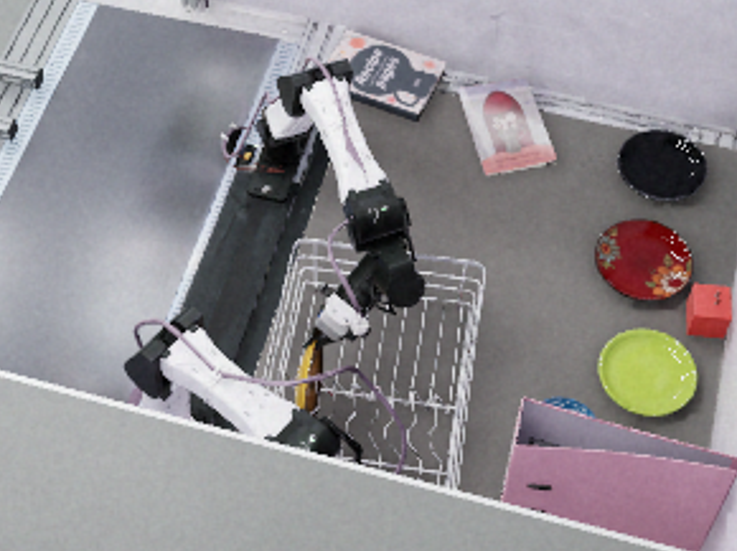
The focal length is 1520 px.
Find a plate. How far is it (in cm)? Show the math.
Location: (636, 270)
Edges: (610, 226), (678, 294)
Apparent span = sqrt((678 - 610)**2 + (294 - 226)**2) = 96 px
Actual span ~ 15.9 cm
Distance = focal length * actual span / apparent span = 1520 * 15.9 / 96 = 251.8 cm
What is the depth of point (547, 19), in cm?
265.5
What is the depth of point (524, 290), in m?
2.48
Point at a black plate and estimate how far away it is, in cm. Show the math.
Location: (669, 156)
Edges: (617, 166), (706, 166)
Apparent span = 706 - 617 = 89 px
Actual span ~ 15.1 cm
Distance = focal length * actual span / apparent span = 1520 * 15.1 / 89 = 257.9 cm
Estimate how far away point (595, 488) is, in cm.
205.0
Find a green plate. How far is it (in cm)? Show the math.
Location: (649, 377)
Edges: (600, 373), (696, 373)
Apparent span = 696 - 600 = 96 px
Actual span ~ 14.9 cm
Distance = focal length * actual span / apparent span = 1520 * 14.9 / 96 = 235.9 cm
